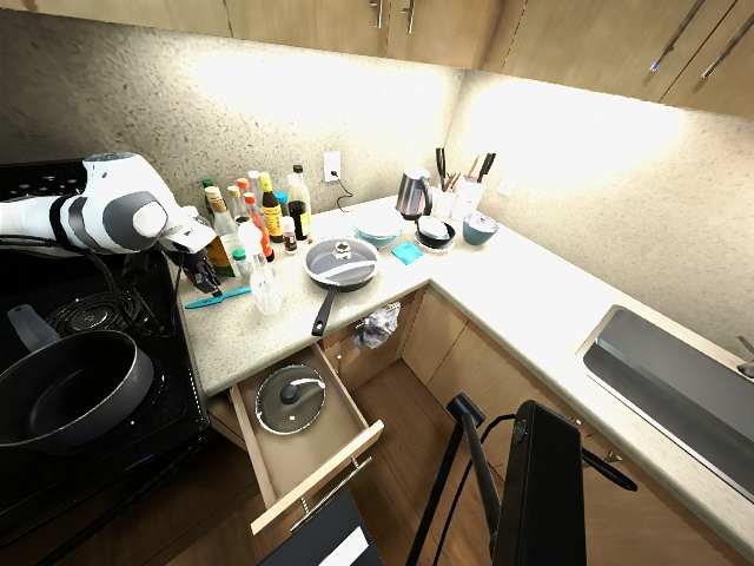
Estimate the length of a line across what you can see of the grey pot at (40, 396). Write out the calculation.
True size ≈ 20.2 cm
Opposite edges: (68, 447), (81, 332)
Size in pixels = sqrt((81 - 68)^2 + (447 - 332)^2) = 116 px
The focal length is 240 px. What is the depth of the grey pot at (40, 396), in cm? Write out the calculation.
Depth = focal length * true size / size in pixels = 240 * 20.2 / 116 = 41.8 cm
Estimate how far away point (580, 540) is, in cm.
12.3
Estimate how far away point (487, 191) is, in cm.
128.1
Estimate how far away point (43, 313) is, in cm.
58.8
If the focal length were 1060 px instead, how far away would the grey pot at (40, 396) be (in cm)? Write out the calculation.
Depth = focal length * true size / size in pixels = 1060 * 20.2 / 116 = 184.6 cm
